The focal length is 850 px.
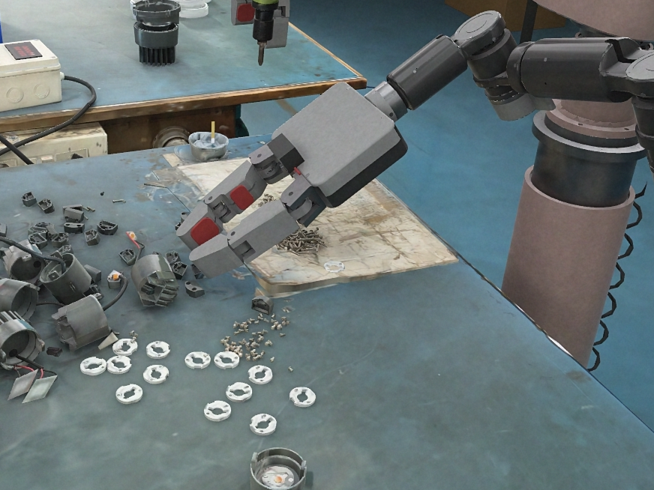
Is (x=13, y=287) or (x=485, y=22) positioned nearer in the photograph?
(x=13, y=287)

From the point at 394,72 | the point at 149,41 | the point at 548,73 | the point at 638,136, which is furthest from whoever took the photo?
the point at 149,41

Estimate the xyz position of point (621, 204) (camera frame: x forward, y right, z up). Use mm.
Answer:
(1203, 413, 58)

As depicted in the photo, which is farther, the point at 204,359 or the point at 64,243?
the point at 64,243

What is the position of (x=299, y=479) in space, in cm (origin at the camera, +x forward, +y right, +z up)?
(69.8, -2.3, -19.1)

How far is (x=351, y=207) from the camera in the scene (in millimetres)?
1158

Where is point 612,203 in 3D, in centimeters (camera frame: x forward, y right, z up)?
(119.6, 39.8, 5.9)

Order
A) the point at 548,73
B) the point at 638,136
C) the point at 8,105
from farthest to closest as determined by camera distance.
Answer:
the point at 8,105 > the point at 548,73 > the point at 638,136

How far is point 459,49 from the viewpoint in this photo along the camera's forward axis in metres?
0.95

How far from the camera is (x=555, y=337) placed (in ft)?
4.26

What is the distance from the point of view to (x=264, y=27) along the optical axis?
45.22 inches

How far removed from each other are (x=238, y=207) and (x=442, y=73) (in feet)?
0.92

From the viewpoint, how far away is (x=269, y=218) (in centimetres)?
91.6

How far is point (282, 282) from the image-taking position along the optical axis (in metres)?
0.97

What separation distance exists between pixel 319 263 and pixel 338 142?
163 mm

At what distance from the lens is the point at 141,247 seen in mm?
1019

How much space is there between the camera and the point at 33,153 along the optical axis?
1368 mm

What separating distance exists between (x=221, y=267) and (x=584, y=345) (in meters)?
0.65

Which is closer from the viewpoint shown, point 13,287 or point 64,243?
point 13,287

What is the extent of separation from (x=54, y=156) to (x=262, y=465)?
2.806 ft

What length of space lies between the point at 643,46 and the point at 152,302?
711mm

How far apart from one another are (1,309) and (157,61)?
848 mm

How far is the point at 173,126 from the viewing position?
4.977ft
